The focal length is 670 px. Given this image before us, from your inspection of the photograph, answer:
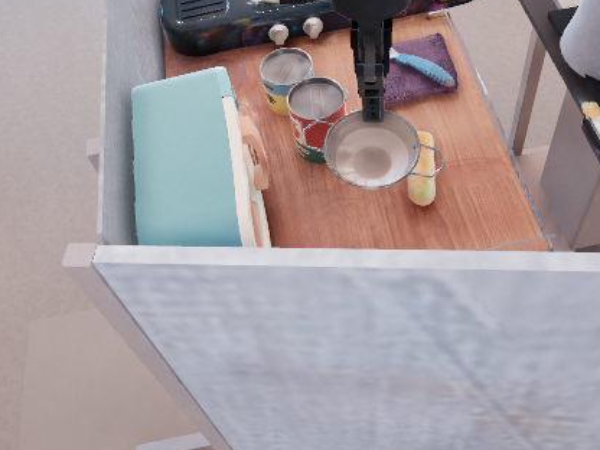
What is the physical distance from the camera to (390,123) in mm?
696

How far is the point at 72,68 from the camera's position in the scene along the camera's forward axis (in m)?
2.02

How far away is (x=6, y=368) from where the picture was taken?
4.922 feet

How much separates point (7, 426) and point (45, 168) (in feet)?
2.27

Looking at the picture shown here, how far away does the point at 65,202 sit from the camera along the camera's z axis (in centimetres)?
173.5

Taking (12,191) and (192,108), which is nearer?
(192,108)

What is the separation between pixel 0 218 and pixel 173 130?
4.159 ft

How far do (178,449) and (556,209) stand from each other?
2.901 feet

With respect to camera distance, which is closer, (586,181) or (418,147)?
(418,147)

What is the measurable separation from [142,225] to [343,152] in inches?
9.05

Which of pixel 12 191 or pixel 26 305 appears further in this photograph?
pixel 12 191

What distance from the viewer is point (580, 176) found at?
116.6 cm

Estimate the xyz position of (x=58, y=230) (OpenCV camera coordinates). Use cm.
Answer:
(-60.6, 1.1, 169.0)

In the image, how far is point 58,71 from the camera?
201.6 cm

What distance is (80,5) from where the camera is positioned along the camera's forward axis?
218.3 cm

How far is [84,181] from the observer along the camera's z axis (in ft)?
5.80

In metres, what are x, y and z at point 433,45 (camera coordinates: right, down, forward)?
(0.175, -0.235, 0.859)
